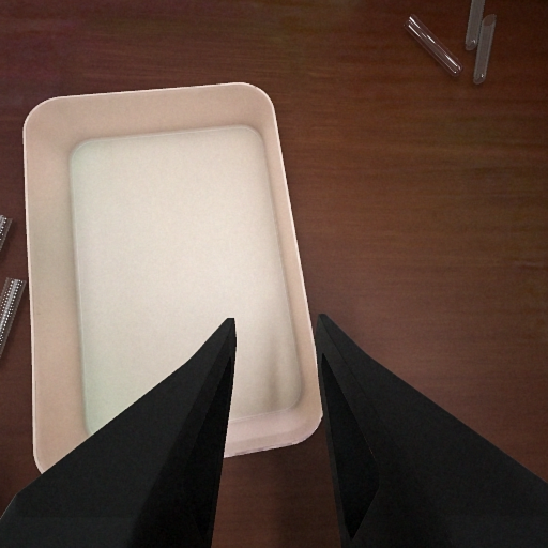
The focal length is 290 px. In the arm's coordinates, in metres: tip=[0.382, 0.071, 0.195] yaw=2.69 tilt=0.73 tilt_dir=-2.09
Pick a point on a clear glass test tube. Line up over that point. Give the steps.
Clear glass test tube: at (413, 21)
Spot straight below the gripper: (264, 322)
Gap right in the picture: about 0.141 m
Gap up in the picture: about 0.287 m
Picture right, in the arm's axes = (cos(yaw), sin(yaw)) = (cos(2.69), sin(2.69)) = (-0.900, 0.436)
Picture up, in the arm's axes = (-sin(yaw), cos(yaw)) = (-0.436, -0.900)
Move = gap right * picture right + gap up * picture up = 0.141 * (-0.900, 0.436) + 0.287 * (-0.436, -0.900) = (-0.252, -0.197) m
Target = tip + move = (0.382, 0.071) + (-0.252, -0.197) = (0.130, -0.126) m
Distance to move = sqrt((-0.252)^2 + (-0.197)^2) = 0.320 m
Lined up already (within 0.02 m)? 0.320 >= 0.02, so no
